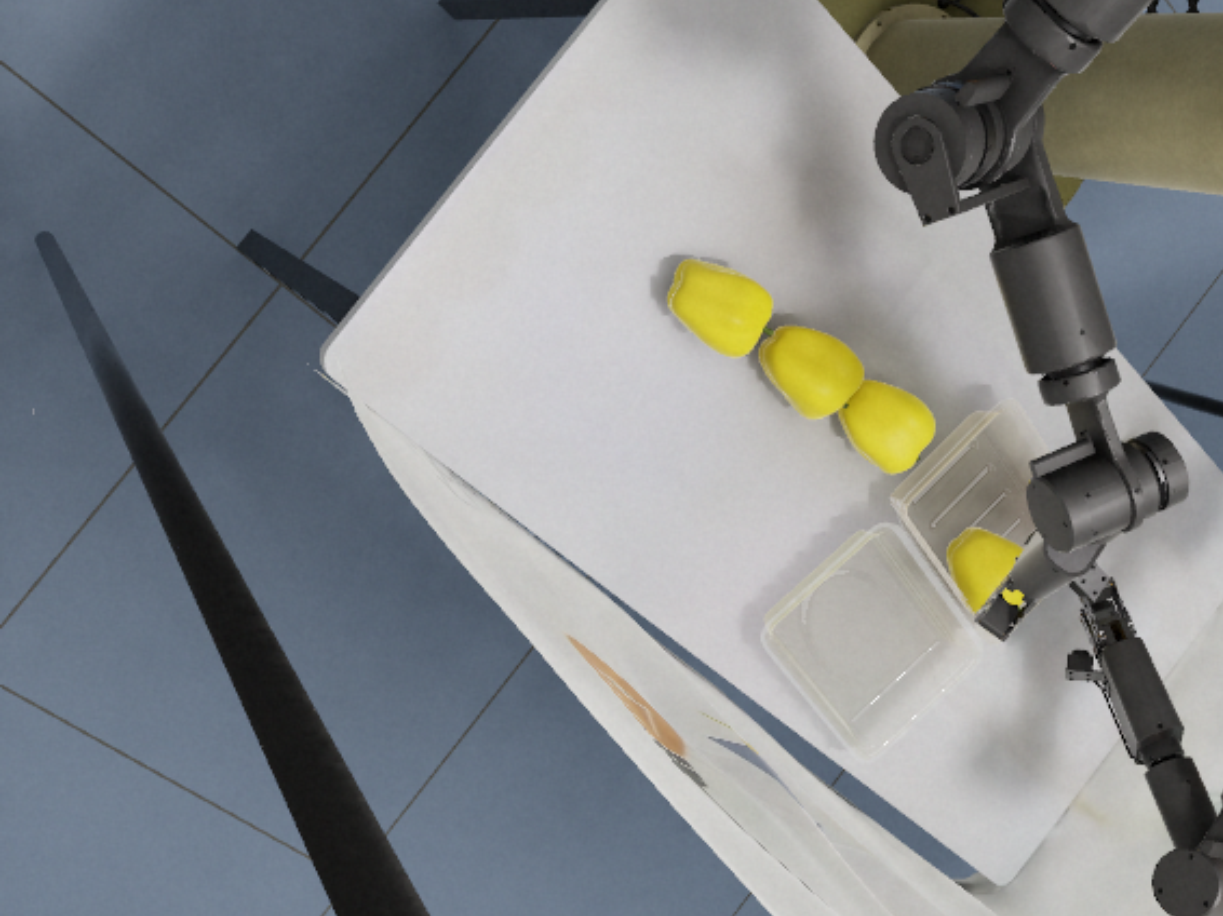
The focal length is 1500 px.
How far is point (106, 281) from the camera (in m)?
1.777
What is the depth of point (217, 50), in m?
1.764
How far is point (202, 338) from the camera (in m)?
1.841
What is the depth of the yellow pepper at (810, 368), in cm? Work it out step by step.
Physical size ≈ 6.8 cm
Opposite edges: (784, 395), (840, 339)
Size in pixels = √((840 - 784)² + (395 - 339)²) = 79 px
Depth = focal length · physical size / size in pixels = 1500 · 6.8 / 79 = 129.1 cm
